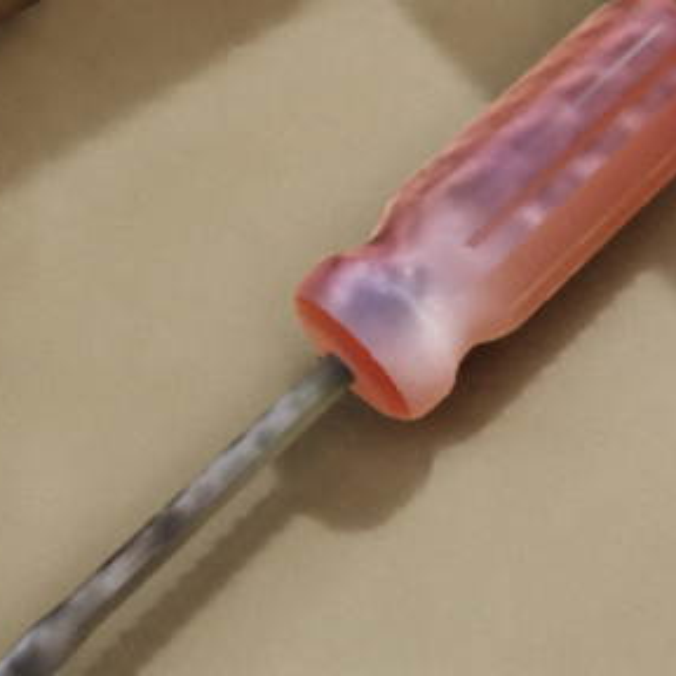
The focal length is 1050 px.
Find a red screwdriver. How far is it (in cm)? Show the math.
Position in the image: (435, 252)
Endpoints: (293, 294), (410, 417)
Size in the image = sqrt((410 - 293)^2 + (417 - 294)^2) = 170 px
Real size ≈ 2.6 cm
Depth = focal length * real size / size in the image = 1050 * 2.6 / 170 = 16.1 cm
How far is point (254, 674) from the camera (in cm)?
15.6
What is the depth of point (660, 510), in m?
0.161
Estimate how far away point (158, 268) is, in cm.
18.8
